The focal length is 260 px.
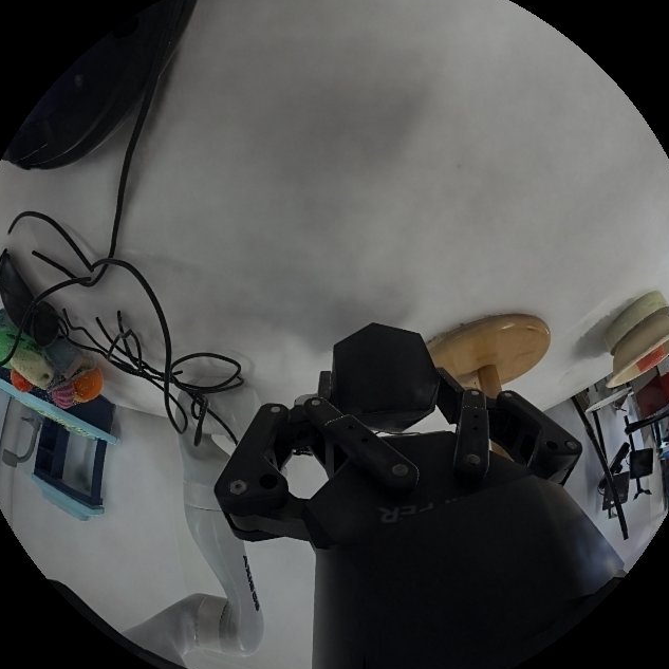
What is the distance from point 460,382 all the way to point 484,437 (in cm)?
21.0

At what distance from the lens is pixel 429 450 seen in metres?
0.085

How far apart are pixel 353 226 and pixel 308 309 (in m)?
0.076

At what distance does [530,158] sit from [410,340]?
0.120m

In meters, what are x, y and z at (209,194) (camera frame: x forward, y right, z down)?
(0.108, -0.063, -0.071)

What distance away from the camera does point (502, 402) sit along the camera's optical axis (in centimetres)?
11.0

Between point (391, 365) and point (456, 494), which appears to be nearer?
point (456, 494)

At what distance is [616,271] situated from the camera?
0.416 ft

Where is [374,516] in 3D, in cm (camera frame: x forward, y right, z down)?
(5.9, 1.1, 5.0)

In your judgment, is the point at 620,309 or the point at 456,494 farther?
the point at 620,309

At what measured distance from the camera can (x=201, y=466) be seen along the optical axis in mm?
230

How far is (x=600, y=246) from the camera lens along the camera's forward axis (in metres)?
0.113

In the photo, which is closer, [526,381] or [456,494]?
[456,494]

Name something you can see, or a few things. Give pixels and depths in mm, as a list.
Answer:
- black faceted block (386, 391): 126 mm
- beige bowl (627, 355): 161 mm

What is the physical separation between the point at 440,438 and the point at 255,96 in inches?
6.17

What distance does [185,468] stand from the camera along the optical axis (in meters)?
0.231

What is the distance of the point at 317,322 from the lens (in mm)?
201

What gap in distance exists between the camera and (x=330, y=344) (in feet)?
0.745
